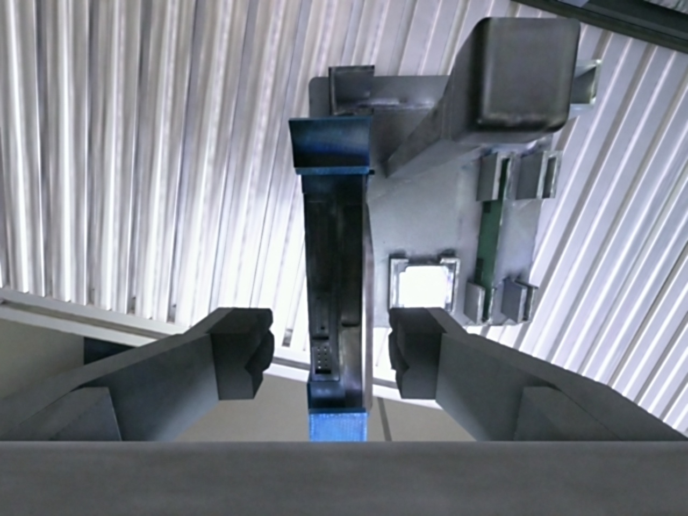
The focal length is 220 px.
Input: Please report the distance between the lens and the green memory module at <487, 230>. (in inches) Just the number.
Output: 7.6
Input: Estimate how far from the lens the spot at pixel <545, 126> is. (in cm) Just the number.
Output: 6.0
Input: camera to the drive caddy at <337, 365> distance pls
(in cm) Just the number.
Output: 6.5
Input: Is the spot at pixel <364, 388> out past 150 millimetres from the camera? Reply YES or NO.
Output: NO.
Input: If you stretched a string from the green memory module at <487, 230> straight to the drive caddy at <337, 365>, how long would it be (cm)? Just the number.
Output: 18.8
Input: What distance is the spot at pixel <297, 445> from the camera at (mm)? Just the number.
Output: 18
